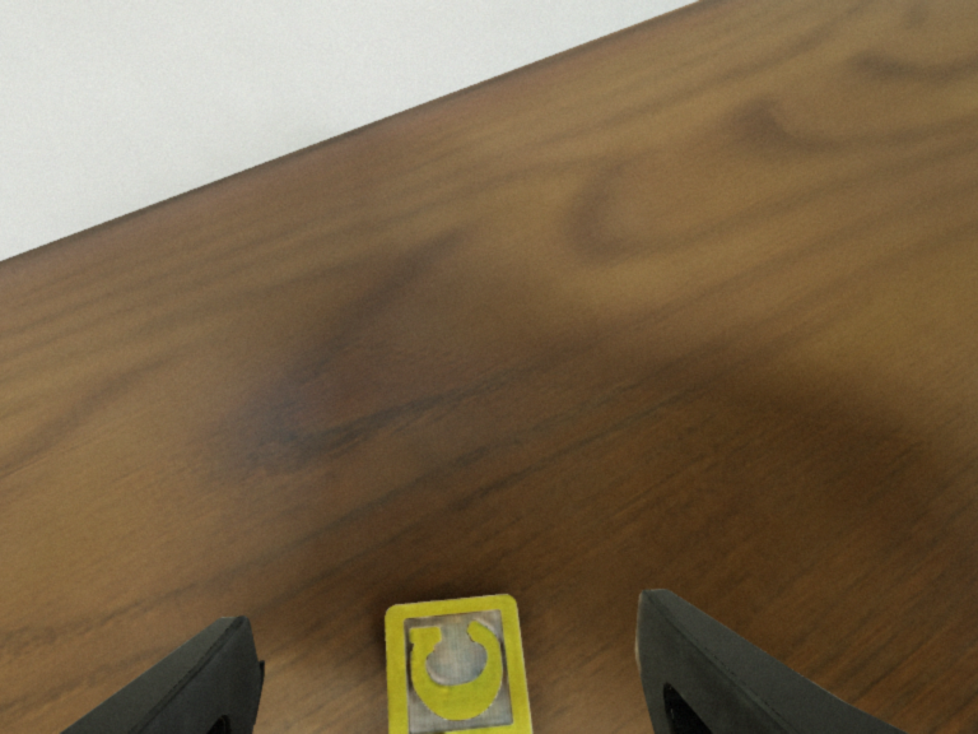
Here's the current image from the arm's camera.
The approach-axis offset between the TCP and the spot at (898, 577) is 5.4 cm.
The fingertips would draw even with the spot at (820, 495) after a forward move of 7.0 cm.
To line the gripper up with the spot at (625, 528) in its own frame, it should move 5.3 cm to the right and 2.8 cm down.
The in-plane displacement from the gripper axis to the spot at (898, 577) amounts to 12.9 cm to the right and 3.8 cm down.
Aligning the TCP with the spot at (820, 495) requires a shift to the right.
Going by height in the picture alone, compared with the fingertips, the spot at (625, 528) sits higher.
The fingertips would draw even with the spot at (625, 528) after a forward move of 6.5 cm.
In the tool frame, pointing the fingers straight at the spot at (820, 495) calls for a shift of 11.4 cm to the right and 2.1 cm down.
